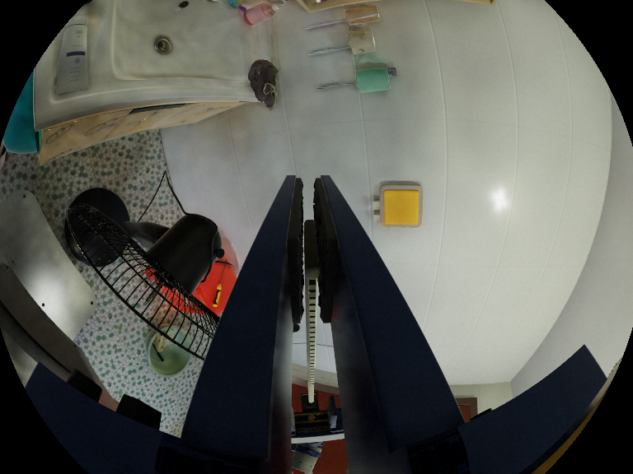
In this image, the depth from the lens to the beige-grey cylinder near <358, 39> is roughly 0.523 m.
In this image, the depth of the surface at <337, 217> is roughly 0.051 m.
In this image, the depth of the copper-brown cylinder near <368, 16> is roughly 0.486 m.
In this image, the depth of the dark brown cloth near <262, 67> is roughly 0.629 m.
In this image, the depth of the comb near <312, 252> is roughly 0.064 m.
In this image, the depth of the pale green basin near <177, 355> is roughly 1.173 m.
